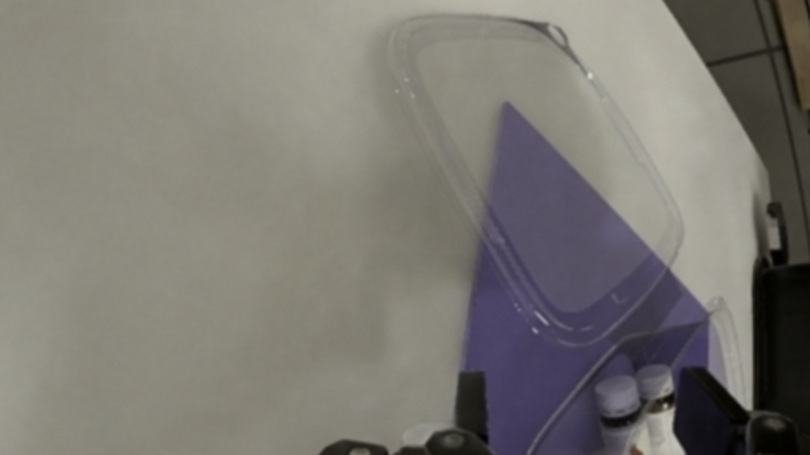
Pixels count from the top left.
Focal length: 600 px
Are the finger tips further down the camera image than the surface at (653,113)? yes
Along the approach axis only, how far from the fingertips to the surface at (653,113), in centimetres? approximately 31.0 cm
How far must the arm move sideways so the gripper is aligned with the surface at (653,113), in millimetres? right by 114 mm
